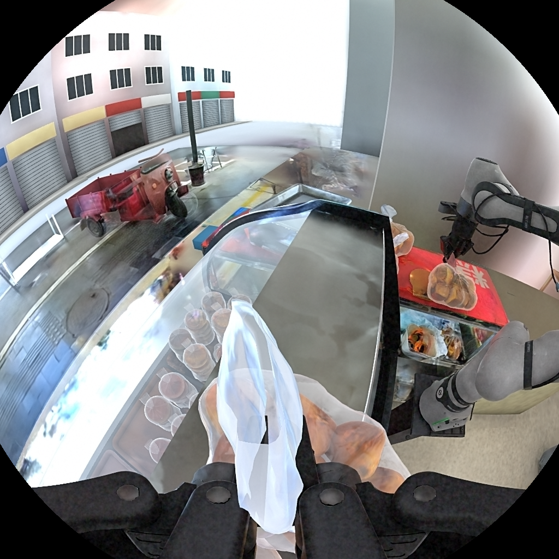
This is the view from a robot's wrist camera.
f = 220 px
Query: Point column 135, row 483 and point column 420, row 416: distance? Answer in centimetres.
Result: 82.1
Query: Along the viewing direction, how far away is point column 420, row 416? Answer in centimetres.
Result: 53.8
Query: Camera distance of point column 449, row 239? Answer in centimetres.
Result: 52.9
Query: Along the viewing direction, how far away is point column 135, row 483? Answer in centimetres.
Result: 2.5
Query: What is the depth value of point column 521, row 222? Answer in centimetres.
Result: 24.4
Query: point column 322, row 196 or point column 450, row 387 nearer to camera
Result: point column 450, row 387
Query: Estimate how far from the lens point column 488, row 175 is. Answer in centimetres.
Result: 33.2
